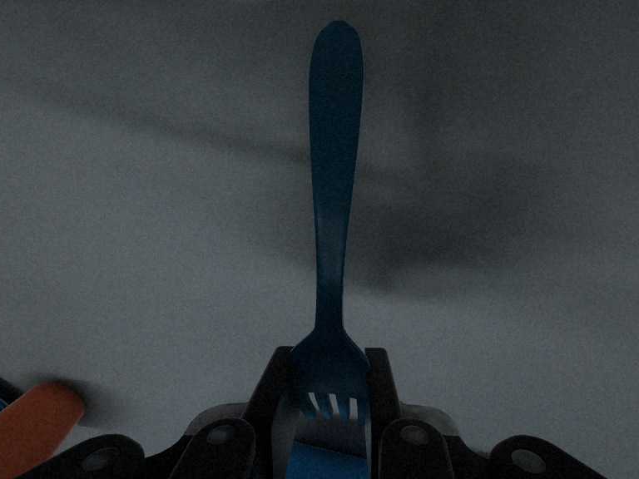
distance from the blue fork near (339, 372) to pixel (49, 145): 15.0 centimetres.
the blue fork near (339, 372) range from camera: 9.2 centimetres.
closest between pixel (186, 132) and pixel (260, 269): Pixel (186, 132).
